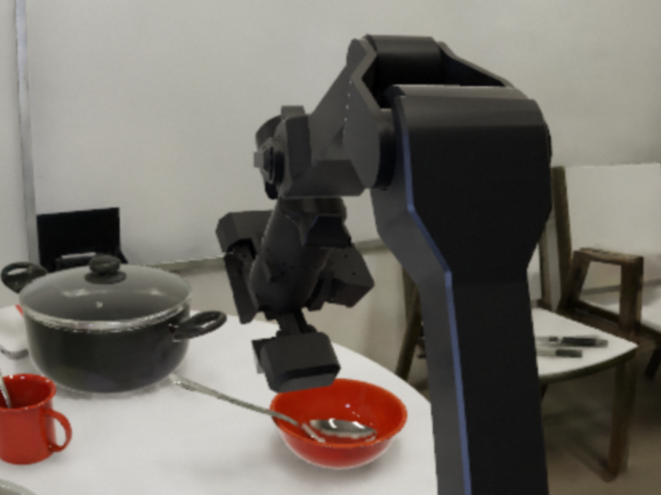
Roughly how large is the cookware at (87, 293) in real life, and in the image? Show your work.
Real span ≈ 24.8 cm
Endpoints: (19, 293), (193, 293)
Span in the image = 193 - 19 = 174 px
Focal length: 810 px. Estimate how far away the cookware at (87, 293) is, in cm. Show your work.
Depth = focal length × real span / span in the image = 810 × 24.8 / 174 = 115.4 cm
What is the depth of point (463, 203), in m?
0.326
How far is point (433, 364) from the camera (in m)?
0.342
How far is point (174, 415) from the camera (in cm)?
104.3
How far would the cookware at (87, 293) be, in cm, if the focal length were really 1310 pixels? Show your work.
Depth = focal length × real span / span in the image = 1310 × 24.8 / 174 = 186.7 cm
